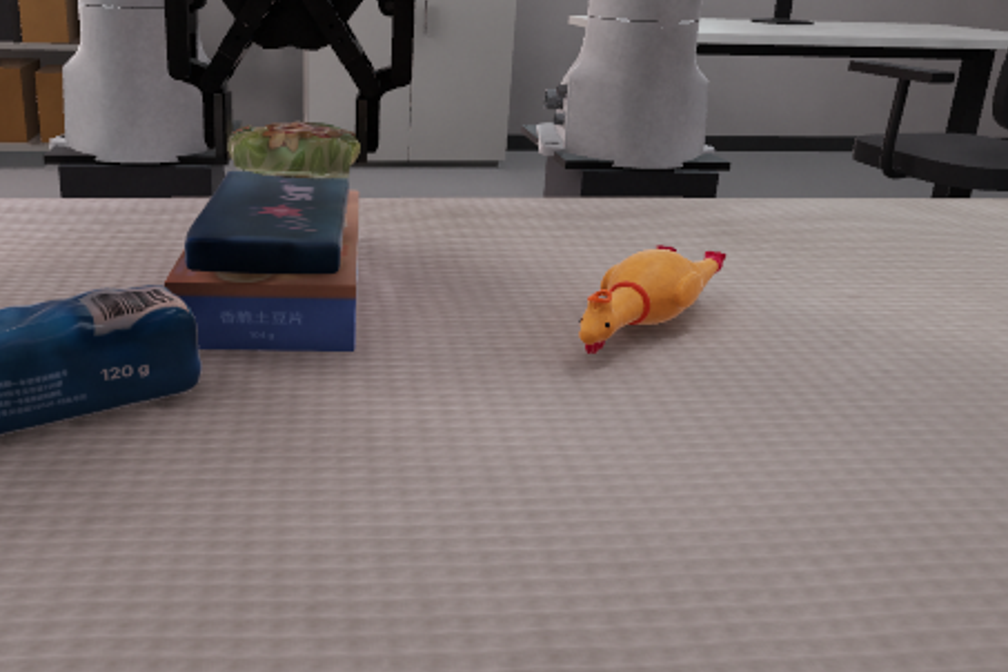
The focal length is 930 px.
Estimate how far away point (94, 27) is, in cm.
85.0
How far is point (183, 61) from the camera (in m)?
0.516
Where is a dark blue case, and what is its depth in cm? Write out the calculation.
Position in the image: (221, 239)
Endpoints: (195, 219), (342, 229)
Size in the image = √((342 − 195)² + (229 − 219)²) = 147 px
True size ≈ 8.1 cm
Distance = focal length × true size ÷ size in the image = 930 × 8.1 ÷ 147 = 51.2 cm
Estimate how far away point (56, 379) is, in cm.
38.4
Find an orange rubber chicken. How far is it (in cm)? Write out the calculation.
Position in the image: (628, 285)
Endpoints: (633, 254), (664, 322)
Size in the image = √((664 − 633)² + (322 − 254)²) = 75 px
True size ≈ 4.1 cm
Distance = focal length × true size ÷ size in the image = 930 × 4.1 ÷ 75 = 50.8 cm
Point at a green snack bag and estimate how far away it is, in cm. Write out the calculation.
Position in the image: (263, 154)
Endpoints: (229, 150), (359, 150)
Size in the image = 359 − 229 = 130 px
True size ≈ 7.3 cm
Distance = focal length × true size ÷ size in the image = 930 × 7.3 ÷ 130 = 52.2 cm
